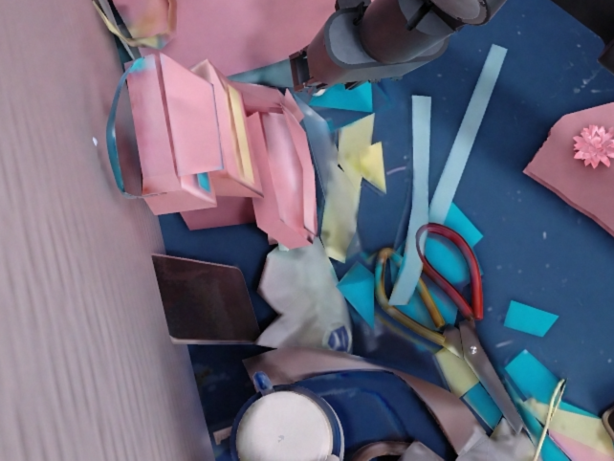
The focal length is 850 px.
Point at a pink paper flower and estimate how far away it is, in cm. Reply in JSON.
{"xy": [597, 148], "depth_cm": 81.8}
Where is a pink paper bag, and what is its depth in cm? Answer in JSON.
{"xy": [176, 107], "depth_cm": 63.3}
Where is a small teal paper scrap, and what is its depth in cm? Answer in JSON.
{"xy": [514, 319], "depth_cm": 77.4}
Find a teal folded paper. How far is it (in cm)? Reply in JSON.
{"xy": [356, 281], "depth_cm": 78.5}
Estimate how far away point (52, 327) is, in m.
0.357
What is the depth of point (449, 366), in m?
0.762
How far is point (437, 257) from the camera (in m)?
0.795
